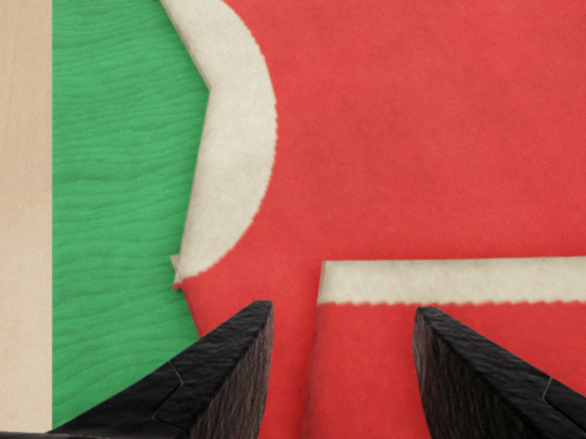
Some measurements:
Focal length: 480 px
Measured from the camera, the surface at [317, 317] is 0.131 m away.
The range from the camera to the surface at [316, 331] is 0.129 m.
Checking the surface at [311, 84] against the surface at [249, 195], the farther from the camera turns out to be the surface at [311, 84].
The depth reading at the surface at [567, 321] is 0.128 m.
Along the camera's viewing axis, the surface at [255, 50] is 0.198 m out.
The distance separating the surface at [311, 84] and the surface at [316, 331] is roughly 0.102 m.
